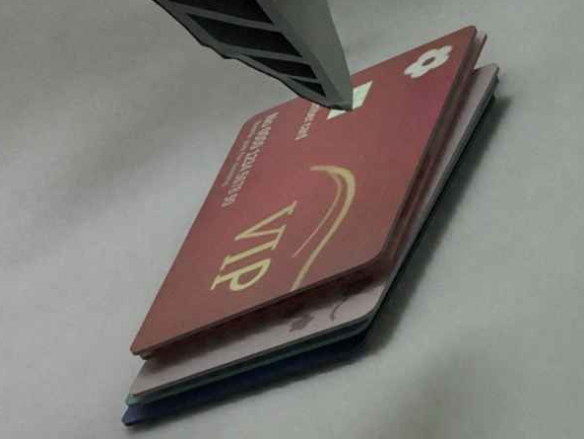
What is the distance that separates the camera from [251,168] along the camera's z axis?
736 mm

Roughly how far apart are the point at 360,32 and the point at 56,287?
0.087 m

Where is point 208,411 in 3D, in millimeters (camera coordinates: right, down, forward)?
(-15, 34, 683)

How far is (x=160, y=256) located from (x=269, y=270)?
76 millimetres

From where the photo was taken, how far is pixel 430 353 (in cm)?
65.3

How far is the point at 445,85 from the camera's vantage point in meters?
0.718

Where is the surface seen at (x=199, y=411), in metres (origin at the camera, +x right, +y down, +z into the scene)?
(-0.016, 0.034, 0.686)

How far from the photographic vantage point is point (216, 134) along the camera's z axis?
0.802 m

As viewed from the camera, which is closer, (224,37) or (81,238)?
(224,37)

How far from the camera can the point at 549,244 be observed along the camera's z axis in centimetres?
66.5

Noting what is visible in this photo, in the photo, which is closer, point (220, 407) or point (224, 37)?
point (224, 37)

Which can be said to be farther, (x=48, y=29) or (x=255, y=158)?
(x=48, y=29)

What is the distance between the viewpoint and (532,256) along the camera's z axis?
2.181 ft

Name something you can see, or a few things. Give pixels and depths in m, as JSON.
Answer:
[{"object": "red card", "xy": [292, 217], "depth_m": 0.703}]

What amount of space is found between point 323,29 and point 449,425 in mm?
69

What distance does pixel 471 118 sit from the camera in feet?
2.335

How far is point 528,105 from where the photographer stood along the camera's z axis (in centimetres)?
72.3

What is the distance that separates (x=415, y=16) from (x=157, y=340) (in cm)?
13.5
